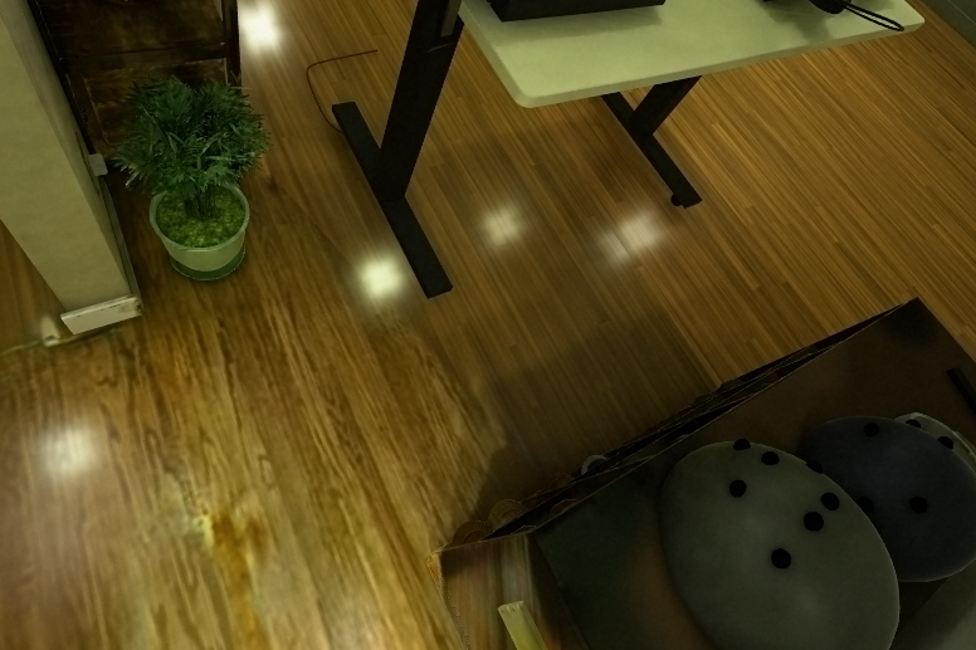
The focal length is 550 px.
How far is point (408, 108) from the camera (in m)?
1.213
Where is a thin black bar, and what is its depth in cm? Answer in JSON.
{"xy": [967, 387], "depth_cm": 100.9}
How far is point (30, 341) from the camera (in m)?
1.157
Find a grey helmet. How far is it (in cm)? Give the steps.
Pixel: (728, 557)
Endpoints: (700, 627), (853, 500)
Apparent size = sqrt((853 - 700)^2 + (627 - 500)^2) = 199 px
Real size ≈ 23.8 cm
Depth = focal length * real size / apparent size = 550 * 23.8 / 199 = 65.8 cm
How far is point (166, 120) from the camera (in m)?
1.011
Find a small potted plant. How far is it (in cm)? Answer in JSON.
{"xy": [199, 238], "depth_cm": 119.2}
